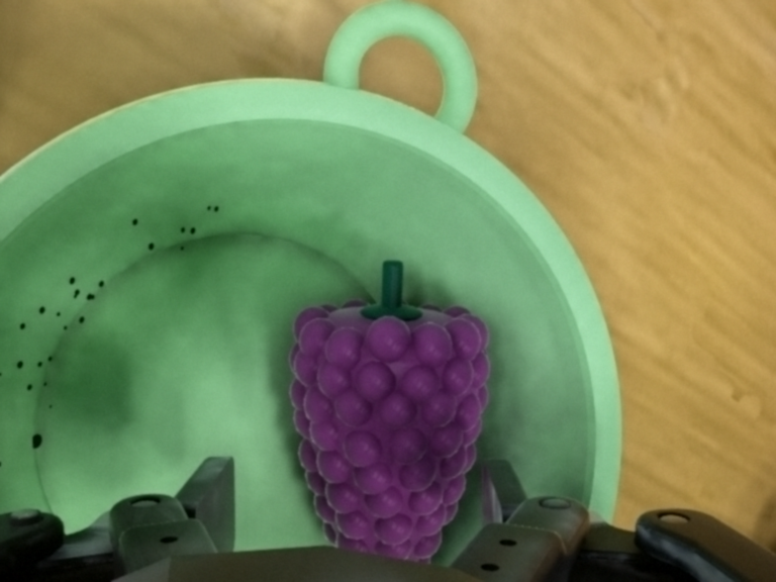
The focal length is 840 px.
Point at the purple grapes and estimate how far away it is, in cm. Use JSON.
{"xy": [394, 385], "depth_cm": 19.0}
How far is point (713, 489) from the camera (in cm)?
28.6
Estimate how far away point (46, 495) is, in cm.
19.9
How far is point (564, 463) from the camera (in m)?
0.205
